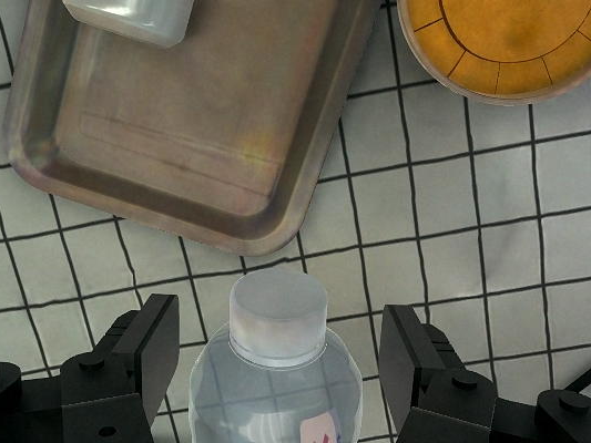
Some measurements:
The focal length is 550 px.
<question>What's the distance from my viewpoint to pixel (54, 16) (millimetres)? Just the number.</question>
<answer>305</answer>
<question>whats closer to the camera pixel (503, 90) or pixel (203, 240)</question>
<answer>pixel (503, 90)</answer>
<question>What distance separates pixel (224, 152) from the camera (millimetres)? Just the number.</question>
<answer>334</answer>
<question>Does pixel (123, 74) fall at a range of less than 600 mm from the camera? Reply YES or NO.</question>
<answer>YES.</answer>
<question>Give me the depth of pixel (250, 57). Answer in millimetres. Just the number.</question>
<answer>322</answer>
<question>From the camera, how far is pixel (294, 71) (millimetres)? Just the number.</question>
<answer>324</answer>
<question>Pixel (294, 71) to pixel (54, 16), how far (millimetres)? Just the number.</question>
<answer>138</answer>
